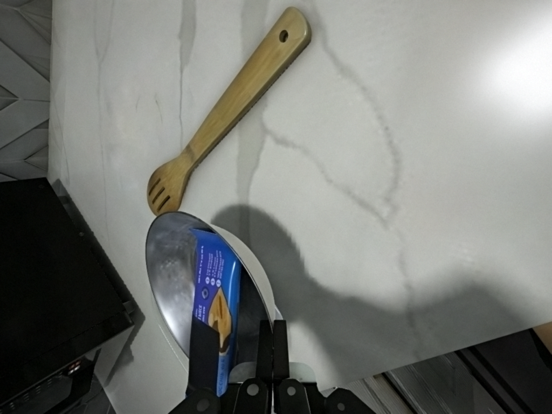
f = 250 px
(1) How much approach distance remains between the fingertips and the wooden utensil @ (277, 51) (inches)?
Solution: Around 3.3 in forward.
